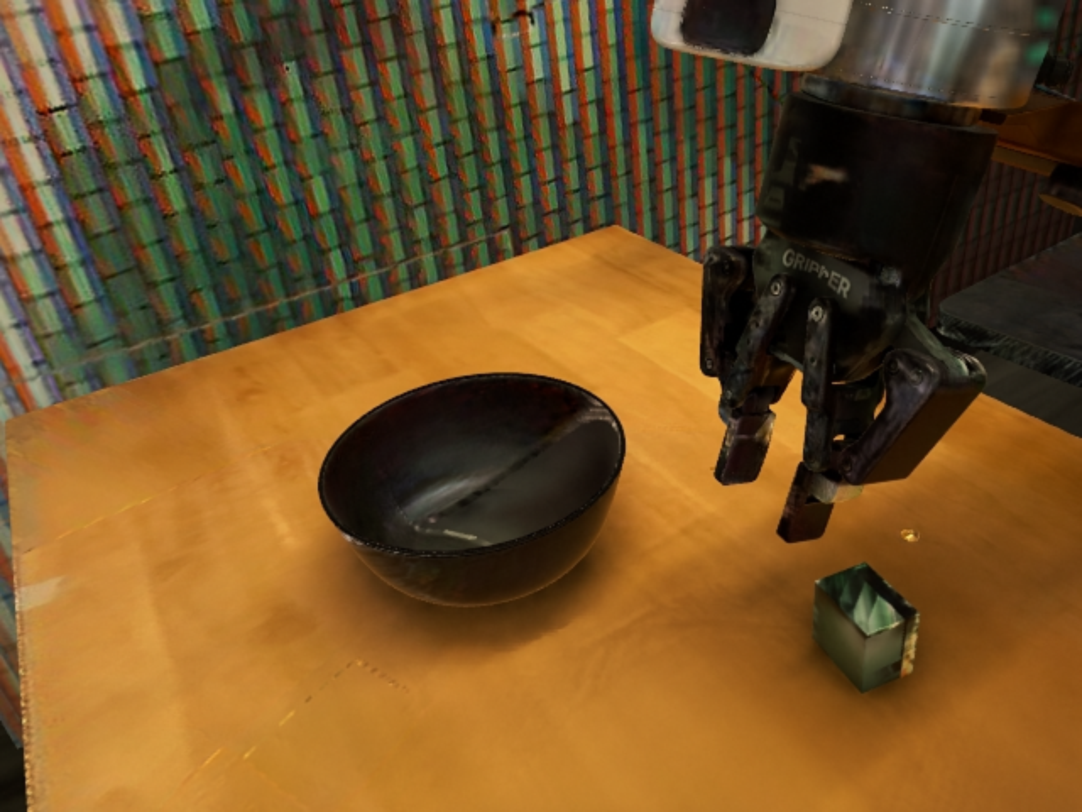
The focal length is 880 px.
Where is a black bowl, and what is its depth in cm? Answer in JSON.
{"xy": [540, 498], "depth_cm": 54.0}
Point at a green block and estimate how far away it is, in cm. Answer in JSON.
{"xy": [854, 603], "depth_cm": 39.3}
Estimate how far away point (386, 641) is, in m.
0.46
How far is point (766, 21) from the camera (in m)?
0.29
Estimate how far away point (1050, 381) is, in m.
1.88
